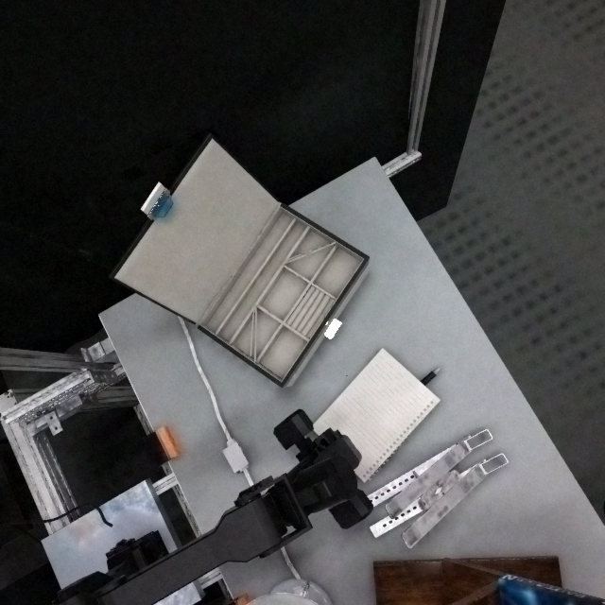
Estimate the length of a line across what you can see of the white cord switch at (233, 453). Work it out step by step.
Actual size ~ 5.8 cm
Edges: (227, 441), (243, 470)
Size in pixels = sqrt((243 - 227)**2 + (470 - 441)**2) = 33 px
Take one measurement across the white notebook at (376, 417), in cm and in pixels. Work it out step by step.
Actual size ~ 13.2 cm
Edges: (345, 389), (403, 442)
Size in pixels = sqrt((403 - 345)**2 + (442 - 389)**2) = 79 px
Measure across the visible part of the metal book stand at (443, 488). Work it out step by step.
Actual size ~ 25.6 cm
Edges: (371, 532), (502, 453)
Size in pixels = sqrt((502 - 371)**2 + (532 - 453)**2) = 153 px
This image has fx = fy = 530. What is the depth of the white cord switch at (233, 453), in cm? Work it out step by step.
Distance from the camera = focal length * actual size / size in pixels = 530 * 5.8 / 33 = 93.2 cm
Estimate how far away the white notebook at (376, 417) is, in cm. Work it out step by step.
Distance from the camera = focal length * actual size / size in pixels = 530 * 13.2 / 79 = 88.6 cm
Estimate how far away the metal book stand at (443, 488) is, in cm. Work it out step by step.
Distance from the camera = focal length * actual size / size in pixels = 530 * 25.6 / 153 = 88.7 cm
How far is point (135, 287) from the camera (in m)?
0.775
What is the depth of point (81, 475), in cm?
186.9
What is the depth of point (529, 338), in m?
1.736
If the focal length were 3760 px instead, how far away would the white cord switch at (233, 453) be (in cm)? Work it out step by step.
Distance from the camera = focal length * actual size / size in pixels = 3760 * 5.8 / 33 = 660.8 cm
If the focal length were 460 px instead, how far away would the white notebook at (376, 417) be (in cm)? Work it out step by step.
Distance from the camera = focal length * actual size / size in pixels = 460 * 13.2 / 79 = 76.9 cm
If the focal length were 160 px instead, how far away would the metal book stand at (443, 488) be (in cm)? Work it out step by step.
Distance from the camera = focal length * actual size / size in pixels = 160 * 25.6 / 153 = 26.8 cm
